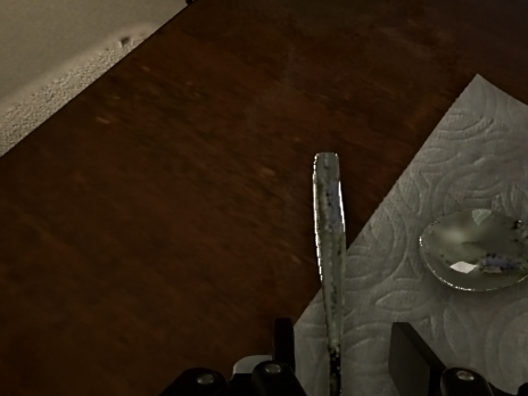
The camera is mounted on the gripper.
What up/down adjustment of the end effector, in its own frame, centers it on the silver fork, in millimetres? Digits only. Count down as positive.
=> -39
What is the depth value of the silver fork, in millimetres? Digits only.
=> 196
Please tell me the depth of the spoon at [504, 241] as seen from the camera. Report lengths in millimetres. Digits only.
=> 199
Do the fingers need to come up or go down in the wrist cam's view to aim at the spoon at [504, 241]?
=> up
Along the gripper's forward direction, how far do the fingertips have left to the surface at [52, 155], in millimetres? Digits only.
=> 70
